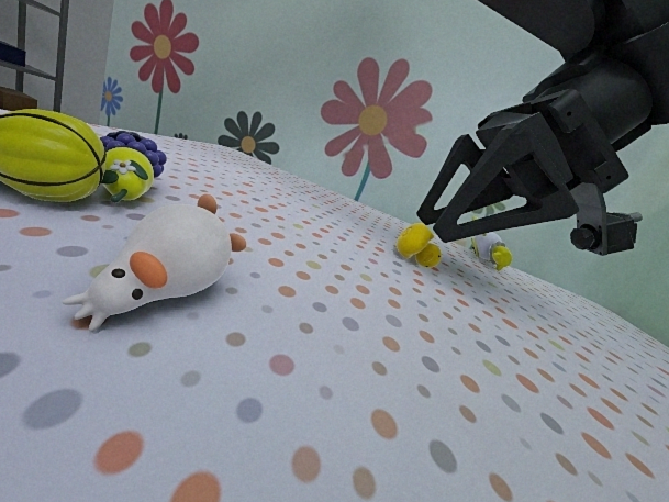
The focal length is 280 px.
Q1. Which is the more distant of the point at column 320, row 280 and the yellow duck figurine at column 419, row 236?
A1. yellow duck figurine at column 419, row 236

Q2. How far is the small white chick figurine at column 198, row 245 located from the purple yellow toy fruit at column 135, row 153 (cm)? Digits only.
A2. 9.5

Q3. camera to the purple yellow toy fruit at column 135, row 153 distance pls
I need it in cm. Digits only.
A3. 13.5

Q4. Checking: how far is the yellow duck figurine at column 419, row 236 from the point at column 218, row 357 (cm)? Digits only.
A4. 17.9

Q5. what is distance of the point at column 218, row 357 to the camera
I need it in cm. Digits only.
A5. 7.4

